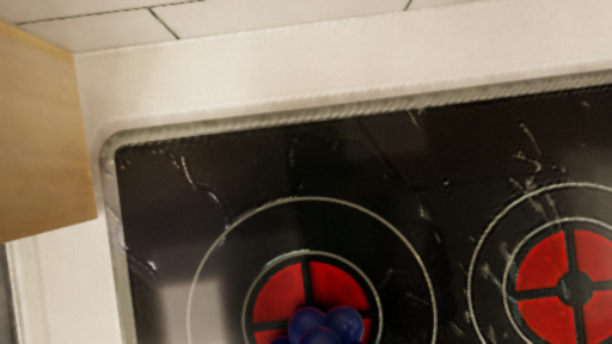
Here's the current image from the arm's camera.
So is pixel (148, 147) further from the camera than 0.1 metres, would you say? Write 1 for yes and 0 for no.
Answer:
1
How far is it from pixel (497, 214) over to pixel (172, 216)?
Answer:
0.140 metres
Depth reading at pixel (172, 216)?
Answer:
0.172 metres
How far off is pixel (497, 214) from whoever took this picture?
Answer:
0.171 metres
